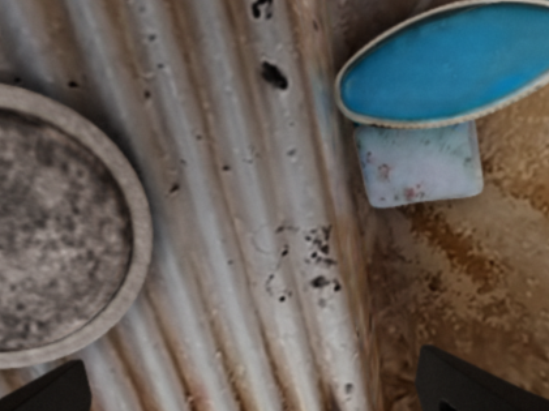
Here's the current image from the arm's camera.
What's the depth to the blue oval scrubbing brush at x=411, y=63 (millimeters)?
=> Roughly 253 millimeters from the viewpoint.
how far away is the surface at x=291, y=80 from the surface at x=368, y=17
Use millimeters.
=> Just about 147 millimeters.
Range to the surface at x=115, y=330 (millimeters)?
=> 172 millimeters or so.
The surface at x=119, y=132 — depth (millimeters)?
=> Approximately 160 millimeters.
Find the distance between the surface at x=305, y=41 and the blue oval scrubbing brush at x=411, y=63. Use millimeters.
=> Around 90 millimeters, point to point.
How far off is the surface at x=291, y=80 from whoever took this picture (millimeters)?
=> Roughly 177 millimeters.
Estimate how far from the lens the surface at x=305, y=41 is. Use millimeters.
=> The camera is 191 millimeters from the surface at x=305, y=41.
